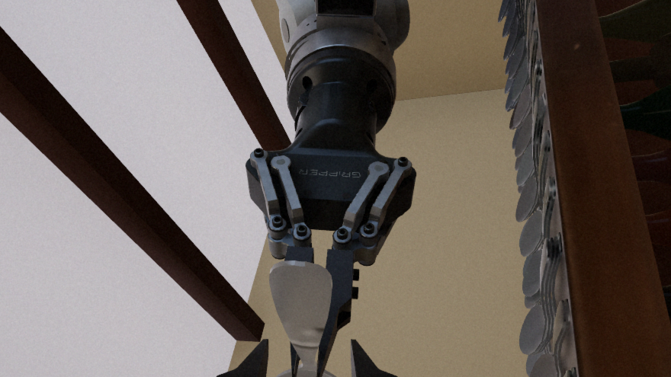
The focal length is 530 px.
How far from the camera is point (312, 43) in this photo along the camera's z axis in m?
0.342

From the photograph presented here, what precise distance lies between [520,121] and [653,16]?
0.616 feet

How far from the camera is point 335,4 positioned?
1.094 feet

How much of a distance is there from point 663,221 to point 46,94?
172.9 cm

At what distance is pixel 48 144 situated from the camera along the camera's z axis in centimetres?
176.6

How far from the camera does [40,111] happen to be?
1.639 metres

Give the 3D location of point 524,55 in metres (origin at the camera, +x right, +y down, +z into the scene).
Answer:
(0.257, -0.180, 0.724)

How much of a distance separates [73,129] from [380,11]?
165.4cm

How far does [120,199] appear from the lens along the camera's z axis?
6.470 feet

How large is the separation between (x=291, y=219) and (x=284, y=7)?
214 millimetres

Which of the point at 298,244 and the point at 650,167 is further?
the point at 650,167

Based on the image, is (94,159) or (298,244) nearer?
(298,244)

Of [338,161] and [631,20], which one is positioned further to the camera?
[631,20]

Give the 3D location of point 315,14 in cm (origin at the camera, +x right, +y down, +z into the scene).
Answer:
(-1.4, -12.2, 36.9)

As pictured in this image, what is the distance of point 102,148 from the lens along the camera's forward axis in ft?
6.180

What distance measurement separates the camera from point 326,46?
332mm

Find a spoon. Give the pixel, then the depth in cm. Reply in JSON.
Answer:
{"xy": [531, 331], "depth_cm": 52.5}

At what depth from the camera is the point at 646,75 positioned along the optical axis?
61.3cm
